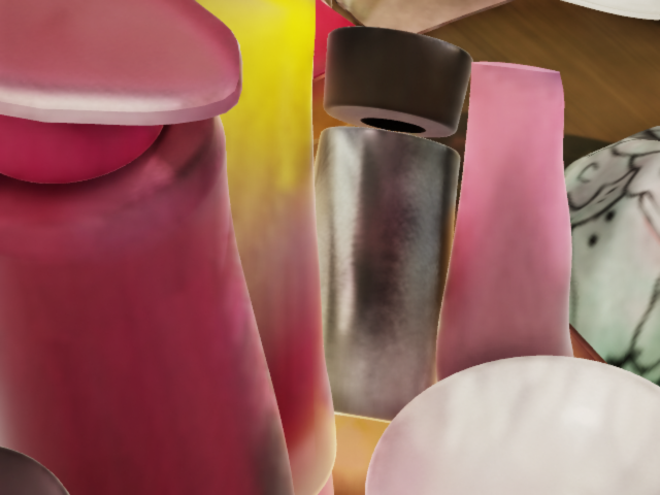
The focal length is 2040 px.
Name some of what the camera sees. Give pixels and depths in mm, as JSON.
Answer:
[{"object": "pink tube", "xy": [493, 285], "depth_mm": 440}]

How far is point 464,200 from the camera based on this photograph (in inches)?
17.14

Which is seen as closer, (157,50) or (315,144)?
(157,50)

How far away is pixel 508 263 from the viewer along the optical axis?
1.435 ft

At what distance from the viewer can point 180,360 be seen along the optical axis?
0.381 metres

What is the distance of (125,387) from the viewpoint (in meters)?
0.379

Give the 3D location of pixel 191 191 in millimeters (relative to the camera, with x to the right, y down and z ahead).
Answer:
(-25, -10, 361)

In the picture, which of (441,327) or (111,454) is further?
(441,327)

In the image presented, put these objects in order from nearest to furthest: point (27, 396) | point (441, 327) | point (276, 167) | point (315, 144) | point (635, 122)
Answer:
point (27, 396) → point (276, 167) → point (441, 327) → point (315, 144) → point (635, 122)

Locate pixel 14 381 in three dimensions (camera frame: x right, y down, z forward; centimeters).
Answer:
(-5.9, 2.5, 38.3)

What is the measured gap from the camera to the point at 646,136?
0.589 metres

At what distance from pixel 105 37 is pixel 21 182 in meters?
0.030

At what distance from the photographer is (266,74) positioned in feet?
1.325

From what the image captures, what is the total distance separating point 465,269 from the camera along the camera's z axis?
17.35 inches

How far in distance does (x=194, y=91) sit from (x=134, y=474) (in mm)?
89

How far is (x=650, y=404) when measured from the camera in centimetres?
43.3

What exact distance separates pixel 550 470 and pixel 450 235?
0.113m

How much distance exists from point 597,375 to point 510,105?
0.064 metres
